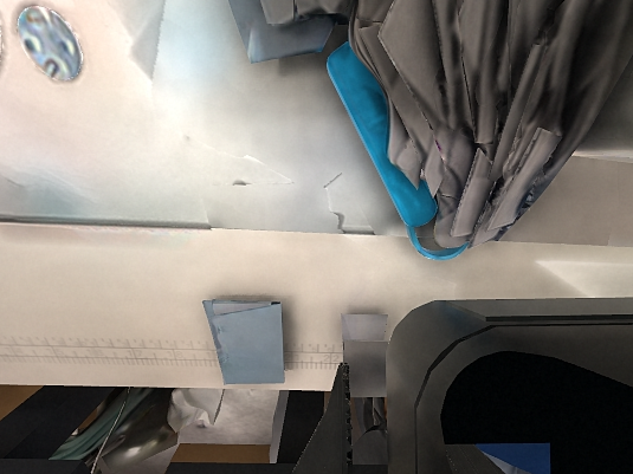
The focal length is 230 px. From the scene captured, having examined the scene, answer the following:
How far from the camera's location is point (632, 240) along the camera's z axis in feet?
0.36

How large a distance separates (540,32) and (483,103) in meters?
0.02

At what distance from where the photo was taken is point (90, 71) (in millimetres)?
109

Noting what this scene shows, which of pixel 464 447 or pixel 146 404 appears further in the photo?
pixel 146 404

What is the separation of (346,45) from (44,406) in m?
0.42

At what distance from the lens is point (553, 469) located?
22 millimetres

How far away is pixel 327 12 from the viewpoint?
0.08 m

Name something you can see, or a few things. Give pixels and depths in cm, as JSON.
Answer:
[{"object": "blue-grey square", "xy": [239, 357], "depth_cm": 13.9}]

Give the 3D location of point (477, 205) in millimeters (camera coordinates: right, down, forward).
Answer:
(69, -13, 93)

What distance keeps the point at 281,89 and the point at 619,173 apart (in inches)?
6.37

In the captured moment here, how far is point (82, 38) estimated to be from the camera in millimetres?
105

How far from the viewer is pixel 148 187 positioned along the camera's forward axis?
12.2 cm

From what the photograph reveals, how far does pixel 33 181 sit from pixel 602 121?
0.779 ft

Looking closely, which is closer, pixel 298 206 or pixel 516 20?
pixel 516 20

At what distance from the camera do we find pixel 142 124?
0.11 m

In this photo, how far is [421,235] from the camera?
11.8 centimetres

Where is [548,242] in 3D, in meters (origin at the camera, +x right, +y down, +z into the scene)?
(0.126, 0.004, 0.113)

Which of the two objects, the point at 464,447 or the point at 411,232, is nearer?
the point at 464,447
